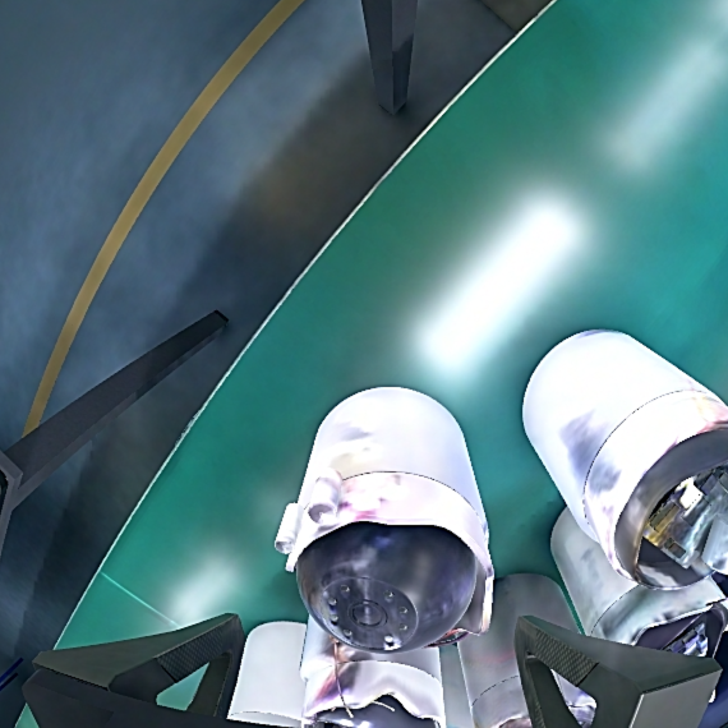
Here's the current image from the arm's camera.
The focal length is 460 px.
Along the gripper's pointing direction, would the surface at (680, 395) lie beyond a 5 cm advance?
No

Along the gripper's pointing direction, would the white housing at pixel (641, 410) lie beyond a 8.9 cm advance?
No

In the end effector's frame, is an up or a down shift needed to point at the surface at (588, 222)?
Up

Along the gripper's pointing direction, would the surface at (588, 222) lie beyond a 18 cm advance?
No

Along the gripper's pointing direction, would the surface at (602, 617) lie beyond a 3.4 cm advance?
Yes

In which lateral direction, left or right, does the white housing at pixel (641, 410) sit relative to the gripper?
Right

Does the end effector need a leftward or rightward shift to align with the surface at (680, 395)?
Right

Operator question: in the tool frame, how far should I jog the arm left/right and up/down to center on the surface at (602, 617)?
Right by 12.2 cm, down by 5.3 cm

